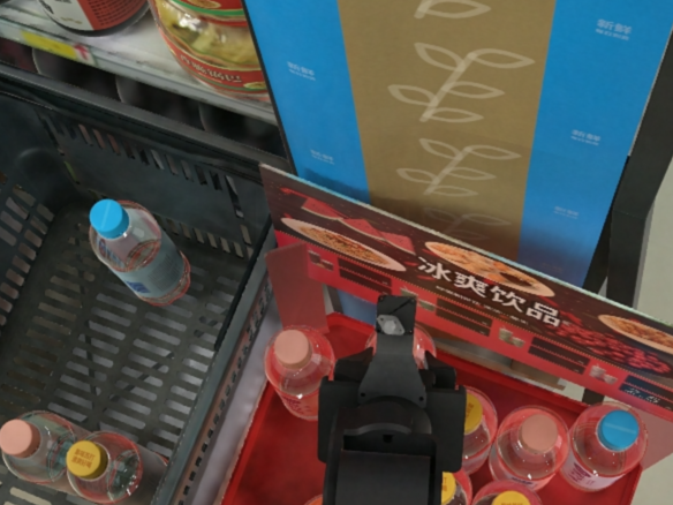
Estimate depth: the blue capped bottle near [148, 257]. Use inches. Spell it out. Answer: Forty-five inches.
What's the depth of the red display stand near [509, 309] in this frame? Use inches. Spell it out. Answer: Thirty-six inches.
Depth reading at point [307, 78]? Use inches. Spell it out. Answer: Twenty-eight inches.
What's the difference between how far point [105, 294] is and how far point [316, 155] is from the camera? Use inches. Spell it out. Answer: Eighteen inches.
From the camera, how far is point [600, 428]? Use inches. Spell it out. Answer: Thirty-nine inches.
Estimate the distance between the camera and point [204, 443]. Use inches. Spell it out. Answer: Forty-nine inches.
Estimate the distance between the camera and point [300, 38]. Use inches. Spell it out. Answer: Twenty-six inches.
